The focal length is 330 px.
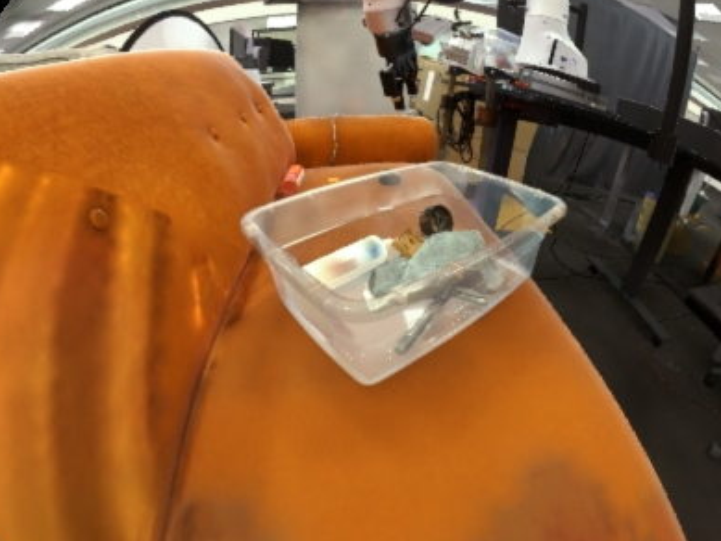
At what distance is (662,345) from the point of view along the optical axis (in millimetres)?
917

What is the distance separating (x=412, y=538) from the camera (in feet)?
0.671

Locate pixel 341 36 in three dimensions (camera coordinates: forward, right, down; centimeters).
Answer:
(106.2, -9.4, -90.1)

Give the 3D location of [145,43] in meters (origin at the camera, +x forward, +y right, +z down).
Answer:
(0.580, -0.554, -0.571)

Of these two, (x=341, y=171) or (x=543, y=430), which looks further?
(x=341, y=171)

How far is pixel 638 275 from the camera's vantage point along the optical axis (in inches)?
40.38

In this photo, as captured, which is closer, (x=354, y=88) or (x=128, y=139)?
(x=128, y=139)

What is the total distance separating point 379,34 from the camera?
20.64 inches

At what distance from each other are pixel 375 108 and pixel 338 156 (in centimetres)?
32.0

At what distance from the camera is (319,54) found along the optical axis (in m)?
1.096

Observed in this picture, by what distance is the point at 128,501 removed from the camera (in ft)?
0.593

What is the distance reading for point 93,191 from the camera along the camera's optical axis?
0.258 m

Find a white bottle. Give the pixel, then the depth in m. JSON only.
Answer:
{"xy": [328, 273], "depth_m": 0.451}

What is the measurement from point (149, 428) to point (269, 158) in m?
0.658

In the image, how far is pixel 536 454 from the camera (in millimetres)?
254

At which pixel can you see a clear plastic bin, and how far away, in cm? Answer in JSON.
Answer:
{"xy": [338, 213], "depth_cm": 49.6}

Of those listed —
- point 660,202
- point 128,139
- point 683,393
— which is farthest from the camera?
point 660,202

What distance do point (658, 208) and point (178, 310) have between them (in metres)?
1.488

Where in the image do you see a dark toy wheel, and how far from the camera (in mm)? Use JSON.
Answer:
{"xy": [443, 217], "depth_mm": 573}

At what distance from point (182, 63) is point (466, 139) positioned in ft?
2.417
